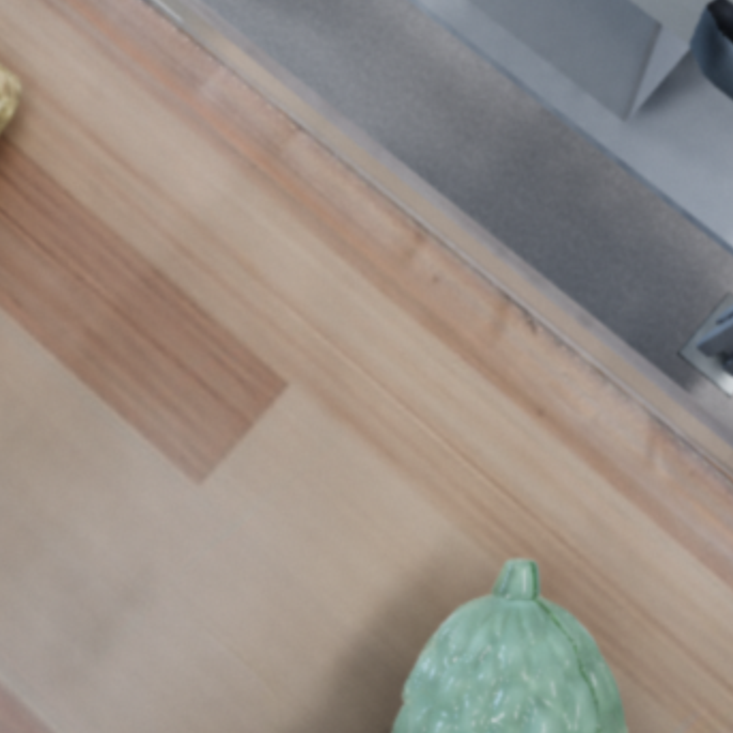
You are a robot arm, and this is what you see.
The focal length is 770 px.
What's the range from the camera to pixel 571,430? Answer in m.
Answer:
0.17 meters.
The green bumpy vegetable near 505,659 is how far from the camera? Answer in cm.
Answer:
12 centimeters.
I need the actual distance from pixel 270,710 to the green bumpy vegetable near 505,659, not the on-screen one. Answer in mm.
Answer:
76 millimeters.
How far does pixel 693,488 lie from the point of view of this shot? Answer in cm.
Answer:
16 centimeters.
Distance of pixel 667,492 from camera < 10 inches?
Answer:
Yes.
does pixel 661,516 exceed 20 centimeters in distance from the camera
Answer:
No.
